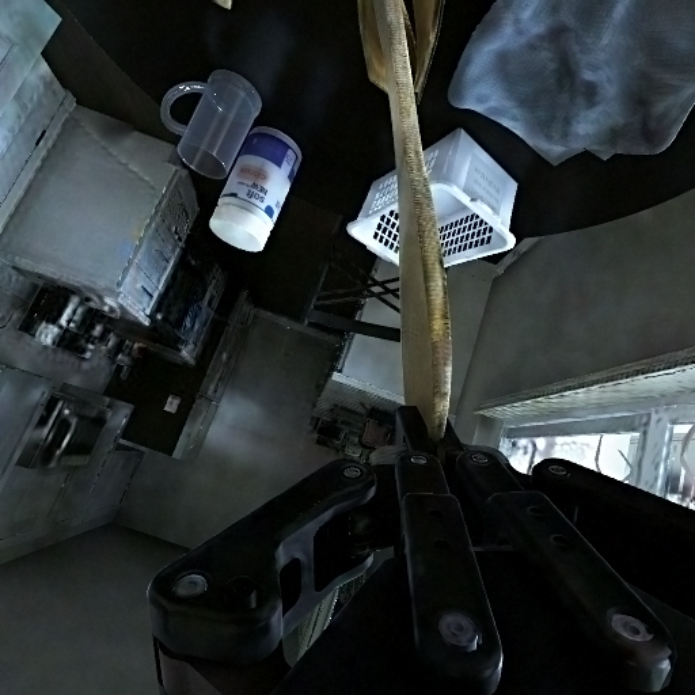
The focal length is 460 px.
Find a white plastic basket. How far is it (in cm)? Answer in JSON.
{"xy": [456, 179], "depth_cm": 69.7}
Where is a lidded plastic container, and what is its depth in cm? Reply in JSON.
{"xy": [257, 196], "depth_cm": 83.1}
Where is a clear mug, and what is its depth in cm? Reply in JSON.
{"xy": [216, 121], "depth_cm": 74.2}
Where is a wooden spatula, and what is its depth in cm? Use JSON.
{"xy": [424, 37], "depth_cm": 32.2}
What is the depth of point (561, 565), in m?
0.079
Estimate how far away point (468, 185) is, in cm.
71.1
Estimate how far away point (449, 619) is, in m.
0.068
